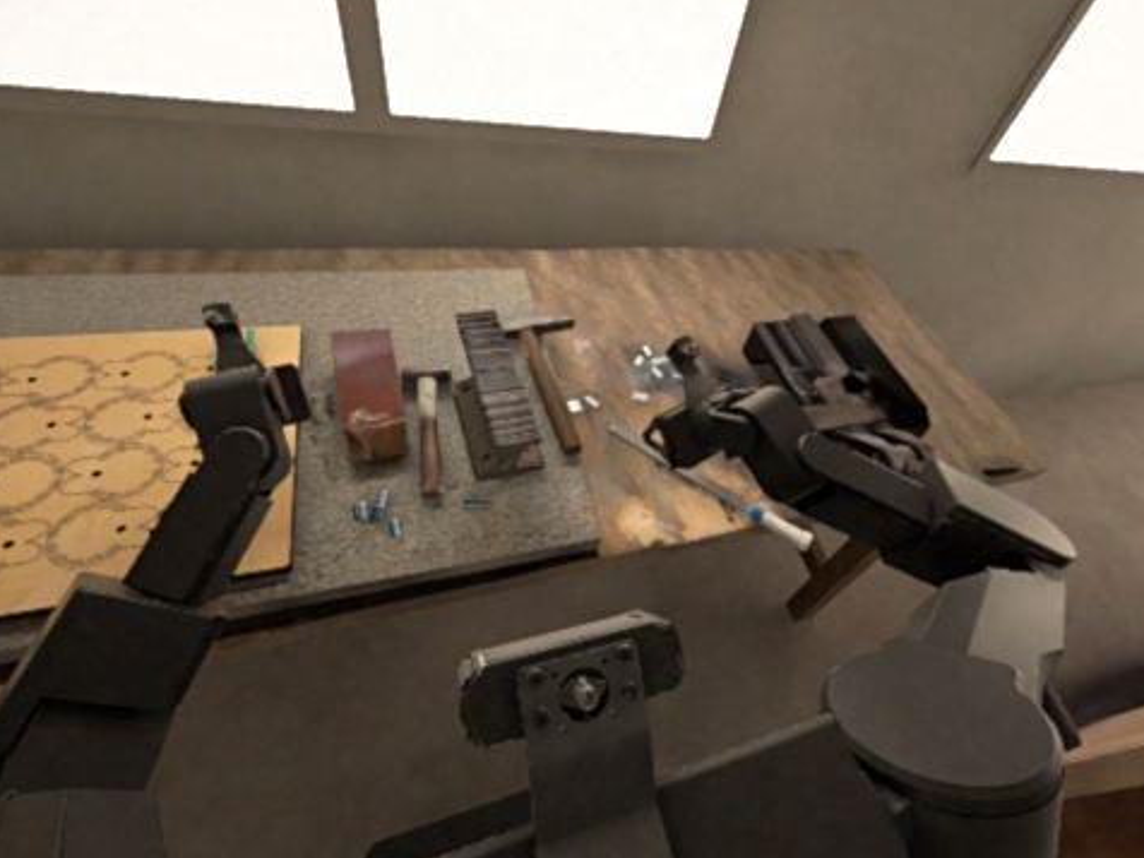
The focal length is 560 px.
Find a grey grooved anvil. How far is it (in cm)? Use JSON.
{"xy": [510, 421], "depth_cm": 71.2}
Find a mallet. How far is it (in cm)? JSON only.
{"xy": [429, 460], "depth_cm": 76.0}
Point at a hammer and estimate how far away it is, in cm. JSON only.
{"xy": [522, 325], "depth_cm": 95.9}
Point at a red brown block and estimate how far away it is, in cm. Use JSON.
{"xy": [376, 412], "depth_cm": 73.8}
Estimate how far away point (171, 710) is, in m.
0.476
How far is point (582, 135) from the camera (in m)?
1.146
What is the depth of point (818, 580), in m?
1.676
